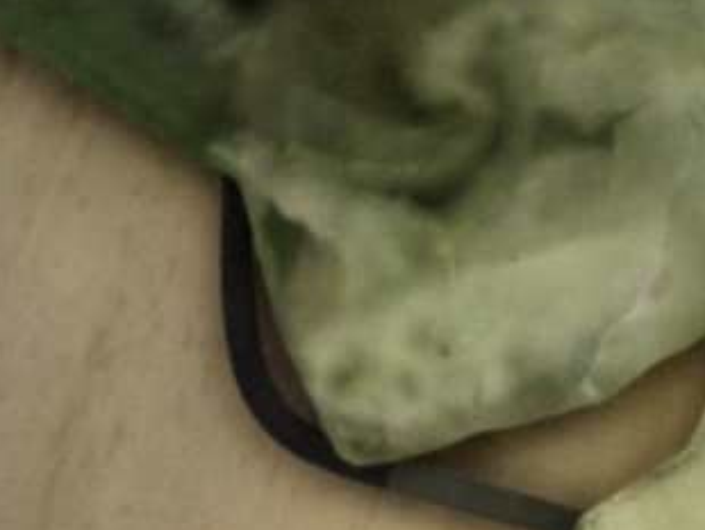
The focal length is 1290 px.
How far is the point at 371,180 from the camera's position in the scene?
0.245 metres

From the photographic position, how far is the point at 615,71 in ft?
0.722

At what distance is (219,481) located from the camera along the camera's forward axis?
0.781ft

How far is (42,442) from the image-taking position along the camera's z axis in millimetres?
242

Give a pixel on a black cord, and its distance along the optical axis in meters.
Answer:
(237,285), 0.246 meters

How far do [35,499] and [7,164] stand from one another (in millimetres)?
68

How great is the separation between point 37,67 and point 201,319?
0.213 ft

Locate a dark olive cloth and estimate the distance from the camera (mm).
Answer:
[694,44], 217 mm

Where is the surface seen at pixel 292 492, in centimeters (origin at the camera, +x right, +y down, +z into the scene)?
(-1.1, 4.2, 23.6)

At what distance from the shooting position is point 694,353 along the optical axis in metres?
0.241

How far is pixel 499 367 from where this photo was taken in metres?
0.225

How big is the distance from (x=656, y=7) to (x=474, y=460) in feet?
0.288

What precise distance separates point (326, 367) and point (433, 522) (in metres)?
0.035

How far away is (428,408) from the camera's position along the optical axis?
22.9 cm

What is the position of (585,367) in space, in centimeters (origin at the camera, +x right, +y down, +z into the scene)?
(4.1, 1.8, 22.6)

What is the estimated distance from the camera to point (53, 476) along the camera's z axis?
24.0 centimetres
